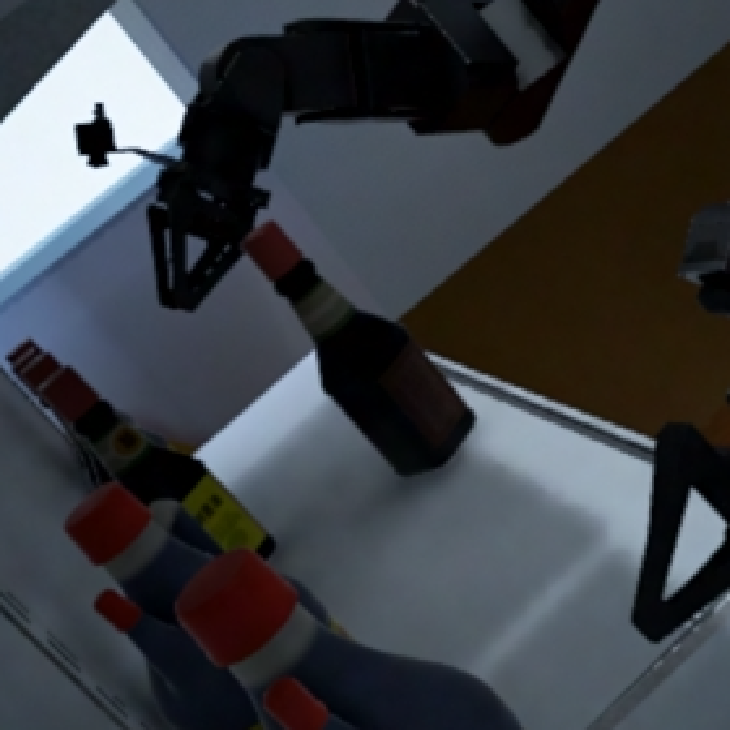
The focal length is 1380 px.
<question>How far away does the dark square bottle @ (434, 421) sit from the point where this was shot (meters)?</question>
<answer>0.993 metres</answer>
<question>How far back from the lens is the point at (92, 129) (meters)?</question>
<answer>1.029 metres</answer>
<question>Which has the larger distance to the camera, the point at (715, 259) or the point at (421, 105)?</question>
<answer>the point at (421, 105)</answer>
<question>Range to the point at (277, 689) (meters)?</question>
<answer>0.408 metres</answer>
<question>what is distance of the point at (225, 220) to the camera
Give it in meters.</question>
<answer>1.029 metres</answer>
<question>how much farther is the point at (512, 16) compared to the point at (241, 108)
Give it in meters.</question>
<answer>0.207 metres</answer>
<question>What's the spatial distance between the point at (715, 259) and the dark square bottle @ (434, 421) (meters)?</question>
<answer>0.565 metres</answer>
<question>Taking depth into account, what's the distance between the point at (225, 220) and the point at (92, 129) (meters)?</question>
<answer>0.112 metres</answer>
